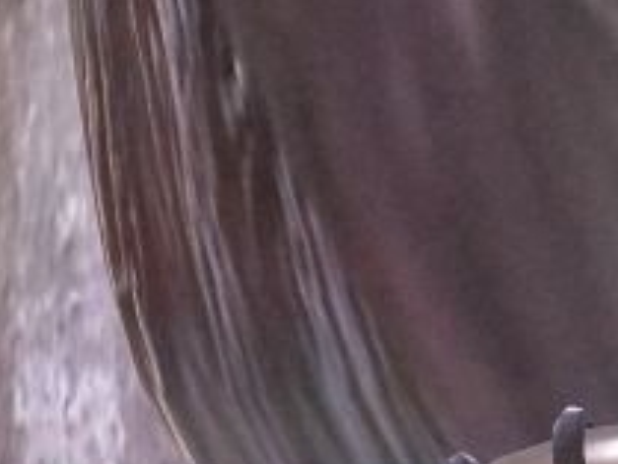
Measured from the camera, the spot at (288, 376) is 37.5 centimeters away.
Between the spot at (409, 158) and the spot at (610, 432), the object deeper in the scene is the spot at (409, 158).
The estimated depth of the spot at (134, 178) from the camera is 41.7 centimeters.
